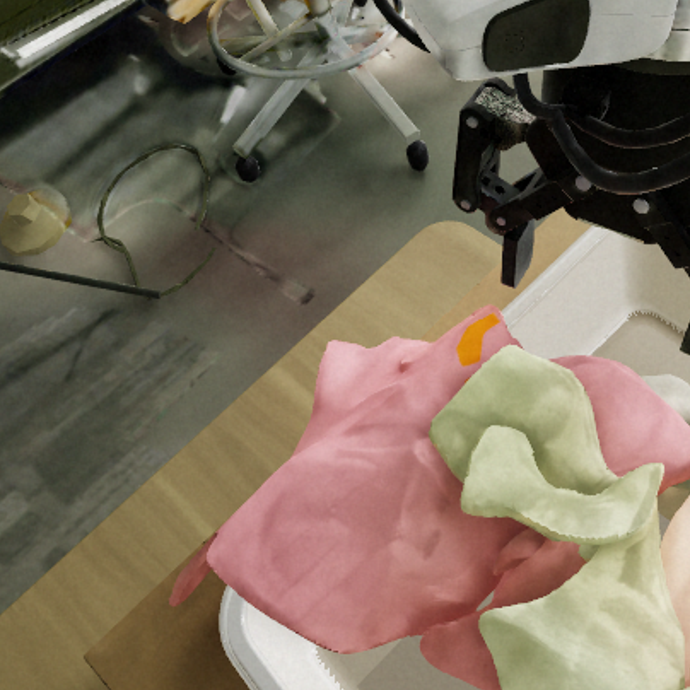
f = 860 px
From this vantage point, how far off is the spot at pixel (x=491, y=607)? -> 431 millimetres.
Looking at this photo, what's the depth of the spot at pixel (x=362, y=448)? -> 448 millimetres.
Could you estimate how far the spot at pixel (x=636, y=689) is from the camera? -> 355 millimetres.
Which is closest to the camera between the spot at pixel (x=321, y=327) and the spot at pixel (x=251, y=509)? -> The spot at pixel (x=251, y=509).
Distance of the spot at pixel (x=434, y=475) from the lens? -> 451 millimetres.
